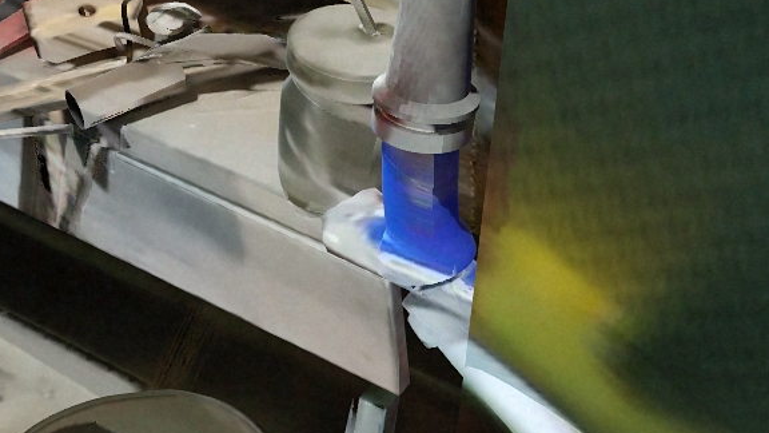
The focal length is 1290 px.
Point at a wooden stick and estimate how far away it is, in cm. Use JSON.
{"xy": [38, 98], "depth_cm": 81.8}
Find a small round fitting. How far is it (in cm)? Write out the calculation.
Location: (179, 18)
Edges: (149, 28), (192, 7)
Size in pixels = sqrt((192 - 149)**2 + (28 - 7)**2) = 48 px
Physical size ~ 3.3 cm
Distance = focal length * physical size / size in pixels = 1290 * 3.3 / 48 = 88.7 cm
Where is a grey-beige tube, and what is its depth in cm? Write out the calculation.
Location: (104, 102)
Edges: (65, 91), (255, 34)
Size in pixels = sqrt((255 - 65)**2 + (91 - 34)**2) = 198 px
Physical size ~ 13.0 cm
Distance = focal length * physical size / size in pixels = 1290 * 13.0 / 198 = 84.7 cm
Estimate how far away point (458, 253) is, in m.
0.609
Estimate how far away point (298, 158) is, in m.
0.726
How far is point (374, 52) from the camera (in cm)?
69.7
